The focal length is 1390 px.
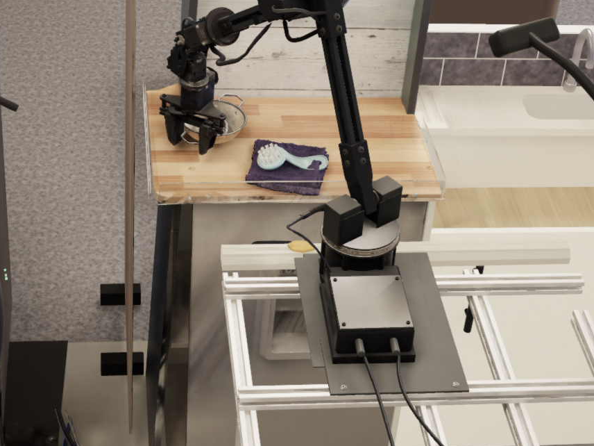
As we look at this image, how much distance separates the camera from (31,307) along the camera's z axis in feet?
8.433

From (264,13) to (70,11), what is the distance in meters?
1.971

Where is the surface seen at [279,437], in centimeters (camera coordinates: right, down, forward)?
(-2.7, 33.9, 220.0)

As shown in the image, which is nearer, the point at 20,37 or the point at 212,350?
the point at 212,350

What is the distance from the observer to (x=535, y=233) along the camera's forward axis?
6.763 feet

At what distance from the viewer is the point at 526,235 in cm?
206.3

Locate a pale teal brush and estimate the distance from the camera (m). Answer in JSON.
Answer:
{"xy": [275, 160], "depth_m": 1.911}

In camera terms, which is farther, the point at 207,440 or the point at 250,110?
the point at 207,440

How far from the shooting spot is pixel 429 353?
1.638 m

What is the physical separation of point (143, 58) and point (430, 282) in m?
1.726

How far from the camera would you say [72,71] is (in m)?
3.245

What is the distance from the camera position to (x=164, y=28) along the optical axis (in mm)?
3445

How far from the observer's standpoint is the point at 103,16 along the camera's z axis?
3469mm

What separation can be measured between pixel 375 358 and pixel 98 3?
2.123 m

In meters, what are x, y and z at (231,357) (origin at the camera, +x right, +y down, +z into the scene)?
(-0.078, 0.161, 1.659)

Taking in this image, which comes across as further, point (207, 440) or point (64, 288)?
point (64, 288)

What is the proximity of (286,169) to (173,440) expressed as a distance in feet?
1.972

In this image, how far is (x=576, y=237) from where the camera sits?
2.076 meters
